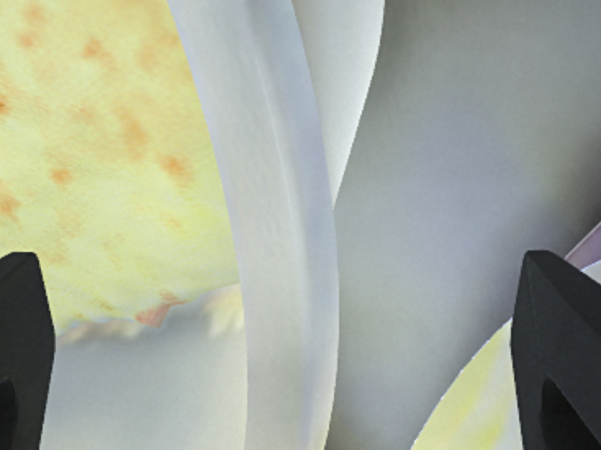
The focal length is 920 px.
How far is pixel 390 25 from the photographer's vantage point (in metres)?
0.210

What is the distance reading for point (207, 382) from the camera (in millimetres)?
205

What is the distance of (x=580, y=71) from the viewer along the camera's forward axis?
19.5cm

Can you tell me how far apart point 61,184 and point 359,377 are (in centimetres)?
12.2

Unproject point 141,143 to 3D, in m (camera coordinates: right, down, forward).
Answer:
(-0.030, -0.015, 0.174)

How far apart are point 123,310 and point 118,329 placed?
0.018m

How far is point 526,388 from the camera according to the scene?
10.1cm

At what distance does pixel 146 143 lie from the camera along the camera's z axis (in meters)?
0.173

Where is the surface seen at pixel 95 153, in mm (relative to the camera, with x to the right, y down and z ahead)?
(-40, -14, 179)

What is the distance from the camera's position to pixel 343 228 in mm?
249

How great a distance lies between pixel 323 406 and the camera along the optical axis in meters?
0.108

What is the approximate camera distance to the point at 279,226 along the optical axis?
9.1 cm

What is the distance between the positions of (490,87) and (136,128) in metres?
0.083

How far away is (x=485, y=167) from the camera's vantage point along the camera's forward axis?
21.8cm

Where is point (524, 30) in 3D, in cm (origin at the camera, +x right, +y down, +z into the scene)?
(4.8, -4.2, 19.6)
